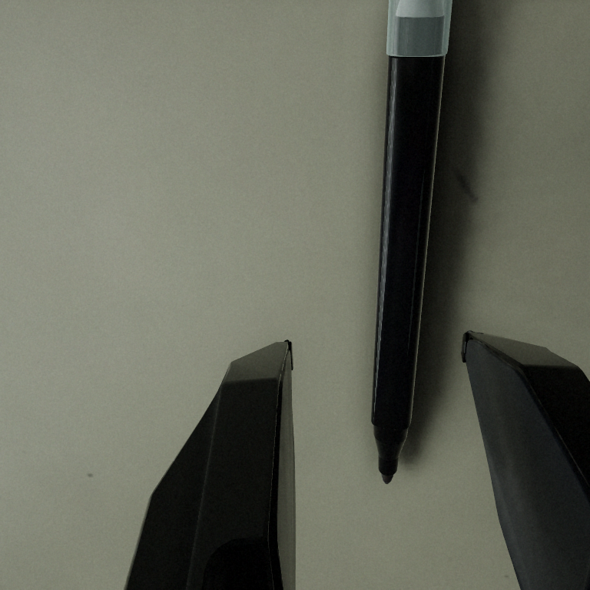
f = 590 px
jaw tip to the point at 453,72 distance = 54mm
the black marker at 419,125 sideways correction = Right by 9mm
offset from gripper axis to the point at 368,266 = Right by 3mm; up by 1mm
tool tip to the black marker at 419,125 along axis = 19mm
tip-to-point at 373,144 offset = Right by 2mm; up by 29mm; forward by 31mm
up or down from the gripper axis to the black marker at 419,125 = Up
